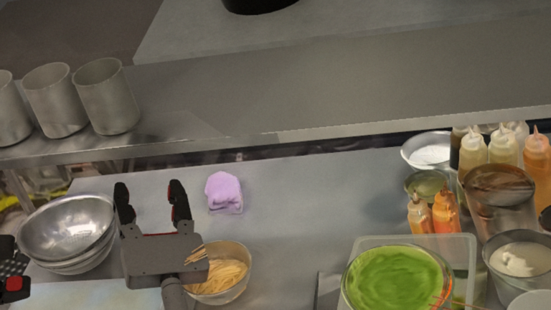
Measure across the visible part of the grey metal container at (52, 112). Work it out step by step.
Physical span ≈ 15.3 cm
Edge pixels: (40, 66), (68, 136)
Span in the image = sqrt((68 - 40)^2 + (136 - 66)^2) = 75 px
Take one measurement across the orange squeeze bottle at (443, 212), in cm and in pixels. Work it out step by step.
Physical span ≈ 5.2 cm
Edge pixels: (432, 214), (458, 211)
Span in the image = sqrt((458 - 432)^2 + (214 - 211)^2) = 26 px
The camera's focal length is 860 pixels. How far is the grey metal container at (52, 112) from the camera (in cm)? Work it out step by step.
Depth = focal length * physical span / span in the image = 860 * 15.3 / 75 = 175.4 cm
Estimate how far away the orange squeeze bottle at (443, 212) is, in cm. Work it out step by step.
Depth = focal length * physical span / span in the image = 860 * 5.2 / 26 = 172.0 cm
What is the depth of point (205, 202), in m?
2.232
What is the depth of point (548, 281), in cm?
165.0
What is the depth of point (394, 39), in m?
1.726
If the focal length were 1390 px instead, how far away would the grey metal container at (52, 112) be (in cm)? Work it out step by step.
Depth = focal length * physical span / span in the image = 1390 * 15.3 / 75 = 283.6 cm
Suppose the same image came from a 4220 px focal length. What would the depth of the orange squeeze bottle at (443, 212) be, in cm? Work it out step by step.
Depth = focal length * physical span / span in the image = 4220 * 5.2 / 26 = 844.0 cm
